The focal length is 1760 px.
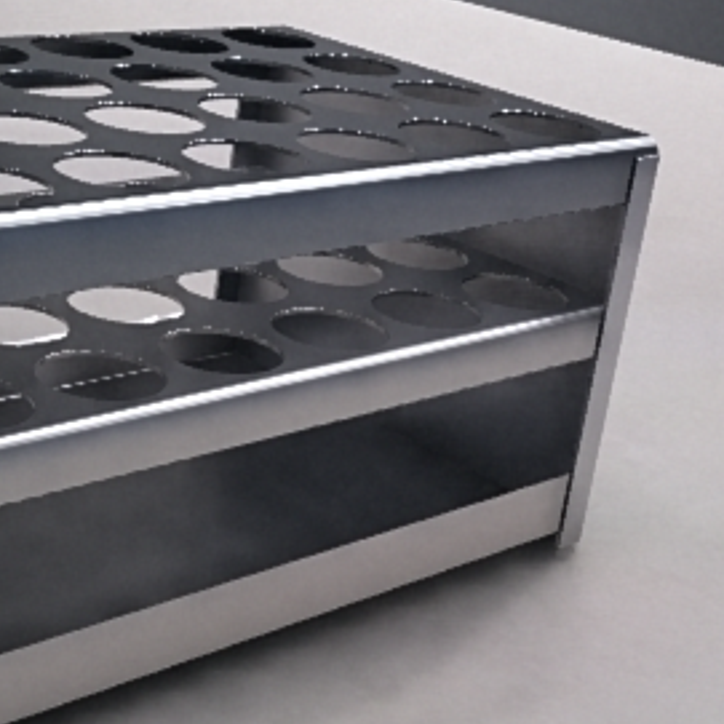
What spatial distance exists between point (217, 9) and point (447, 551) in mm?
655

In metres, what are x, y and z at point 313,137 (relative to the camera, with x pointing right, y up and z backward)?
(-0.011, 0.052, -0.408)

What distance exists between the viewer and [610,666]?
32.6cm

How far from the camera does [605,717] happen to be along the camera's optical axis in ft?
1.01

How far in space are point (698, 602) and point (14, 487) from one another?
15.9 centimetres

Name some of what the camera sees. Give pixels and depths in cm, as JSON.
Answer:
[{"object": "metal test tube rack", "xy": [180, 514], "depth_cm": 34.7}]

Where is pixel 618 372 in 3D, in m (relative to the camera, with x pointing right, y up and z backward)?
(0.068, -0.003, -0.480)

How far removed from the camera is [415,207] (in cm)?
29.8

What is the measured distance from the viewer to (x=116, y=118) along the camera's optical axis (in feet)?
2.22

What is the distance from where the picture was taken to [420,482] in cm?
38.0

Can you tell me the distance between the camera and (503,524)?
35.1 centimetres

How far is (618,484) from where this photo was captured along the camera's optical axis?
40.7 cm

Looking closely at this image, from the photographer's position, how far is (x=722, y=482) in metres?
0.42
